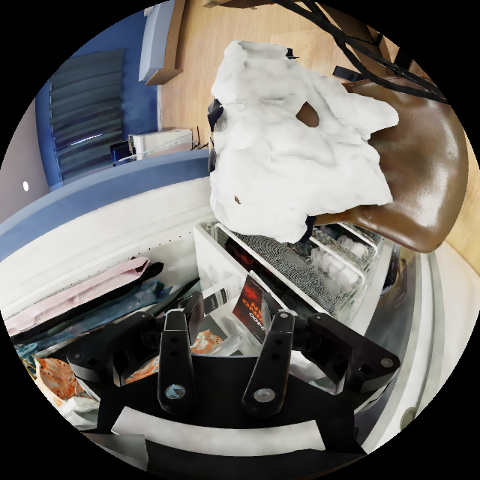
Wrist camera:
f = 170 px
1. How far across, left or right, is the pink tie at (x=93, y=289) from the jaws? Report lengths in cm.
33.2 cm left
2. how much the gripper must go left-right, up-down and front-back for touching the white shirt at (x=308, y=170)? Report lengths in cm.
16.5 cm right, then 19.2 cm up, then 23.7 cm forward
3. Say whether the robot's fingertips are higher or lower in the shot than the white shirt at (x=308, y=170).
lower
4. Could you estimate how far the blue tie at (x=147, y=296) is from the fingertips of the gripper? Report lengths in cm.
around 38.6 cm
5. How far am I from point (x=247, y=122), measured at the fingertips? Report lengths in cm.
around 31.1 cm
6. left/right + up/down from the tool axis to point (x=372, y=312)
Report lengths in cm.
30.8 cm right, then 12.6 cm down
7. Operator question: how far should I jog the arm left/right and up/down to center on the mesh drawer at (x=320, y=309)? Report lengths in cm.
16.5 cm right, then 9.8 cm down
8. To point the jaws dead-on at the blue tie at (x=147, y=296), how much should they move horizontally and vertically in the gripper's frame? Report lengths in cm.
24.9 cm left, then 12.8 cm down
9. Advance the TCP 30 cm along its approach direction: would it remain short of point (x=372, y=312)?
no
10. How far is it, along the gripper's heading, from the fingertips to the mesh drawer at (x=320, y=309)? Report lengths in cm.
around 15.2 cm
